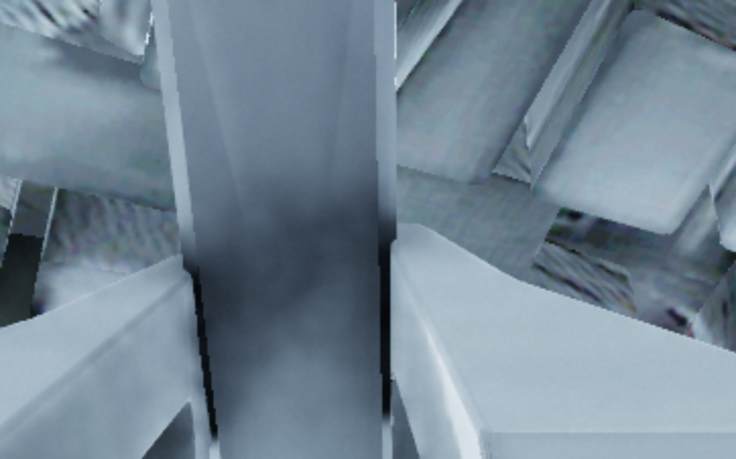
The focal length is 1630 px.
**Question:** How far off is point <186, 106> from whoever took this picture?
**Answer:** 113 mm

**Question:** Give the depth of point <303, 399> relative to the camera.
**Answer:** 136 mm

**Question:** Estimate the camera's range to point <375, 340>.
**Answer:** 131 mm

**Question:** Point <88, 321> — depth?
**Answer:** 104 mm

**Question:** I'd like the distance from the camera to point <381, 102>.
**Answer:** 113 mm

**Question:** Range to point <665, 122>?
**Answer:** 162 mm

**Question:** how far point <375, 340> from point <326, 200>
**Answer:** 16 mm

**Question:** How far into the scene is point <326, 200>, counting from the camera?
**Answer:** 119 mm

